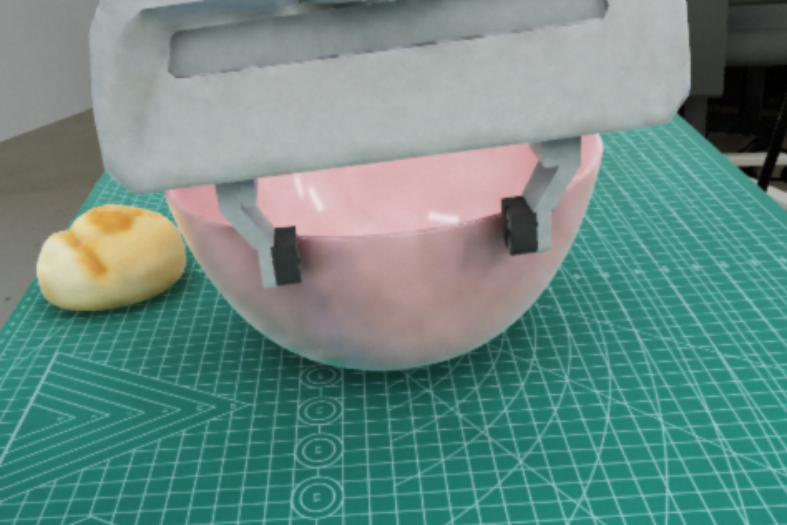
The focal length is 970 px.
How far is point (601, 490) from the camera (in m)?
0.361
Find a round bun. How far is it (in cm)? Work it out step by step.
Position in the image: (115, 258)
Endpoints: (97, 208), (122, 307)
Span in pixels = √((122 − 97)² + (307 − 208)²) = 102 px
Real span ≈ 5.9 cm
Distance from the camera = focal length × real span / span in pixels = 970 × 5.9 / 102 = 56.1 cm
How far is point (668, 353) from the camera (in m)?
0.442
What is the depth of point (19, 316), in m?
0.552
